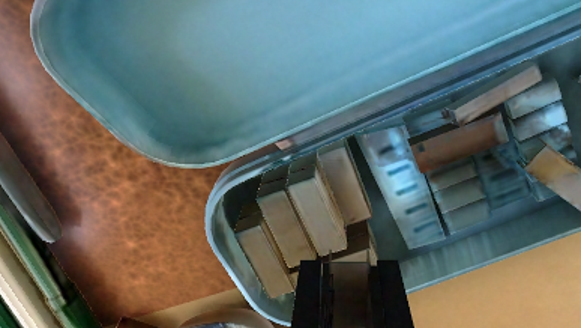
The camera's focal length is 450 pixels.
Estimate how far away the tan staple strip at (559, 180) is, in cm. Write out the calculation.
True size ≈ 1.3 cm
Edge pixels: (552, 190), (573, 162)
Size in the image = sqrt((573 - 552)^2 + (190 - 162)^2) = 35 px
Depth = focal length * true size / size in the image = 450 * 1.3 / 35 = 16.7 cm
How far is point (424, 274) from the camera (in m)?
0.183
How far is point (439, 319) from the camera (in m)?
0.212
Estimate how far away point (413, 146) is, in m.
0.161
